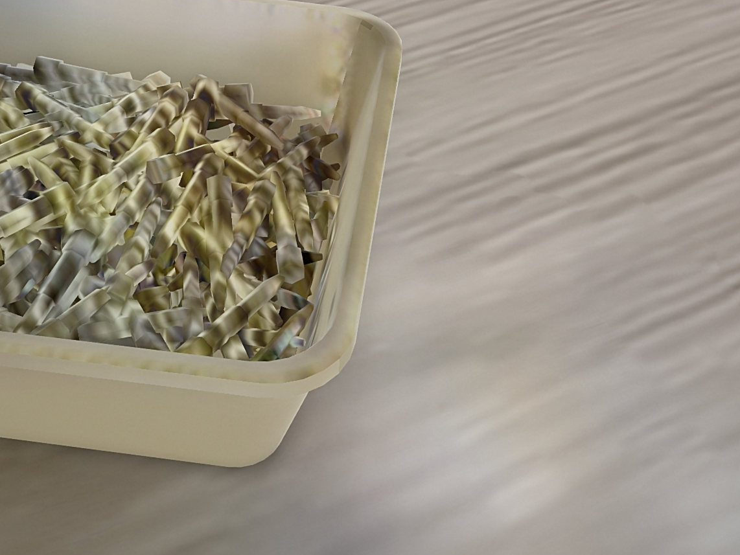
- depth of the screw located at column 96, row 302: 22.0cm
- depth of the point at column 288, row 103: 27.8cm
- depth of the point at column 260, row 399: 19.6cm
- depth of the point at column 138, row 304: 22.4cm
- depth of the point at column 25, row 186: 25.1cm
- depth of the point at column 321, row 315: 21.8cm
